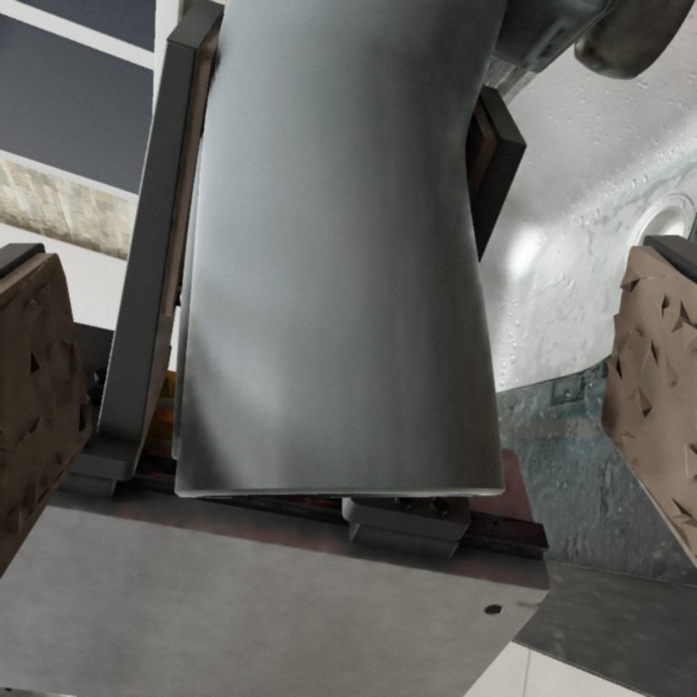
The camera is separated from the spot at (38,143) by one hundred thirty-one centimetres.
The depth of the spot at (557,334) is eighty centimetres.
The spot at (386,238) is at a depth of seven centimetres.
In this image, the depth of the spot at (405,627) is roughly sixteen centimetres.
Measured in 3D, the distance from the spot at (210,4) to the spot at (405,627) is fourteen centimetres.
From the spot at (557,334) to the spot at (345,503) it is seventy centimetres.
